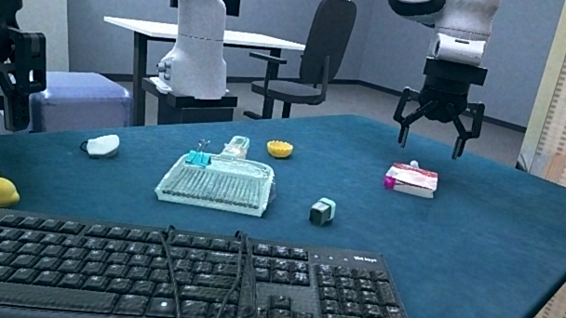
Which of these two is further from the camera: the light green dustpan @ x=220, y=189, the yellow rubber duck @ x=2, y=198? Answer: The light green dustpan.
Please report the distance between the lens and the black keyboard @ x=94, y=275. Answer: 37.1 centimetres.
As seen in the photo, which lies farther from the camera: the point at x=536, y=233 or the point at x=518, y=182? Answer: The point at x=518, y=182.
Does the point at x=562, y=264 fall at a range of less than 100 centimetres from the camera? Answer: Yep.
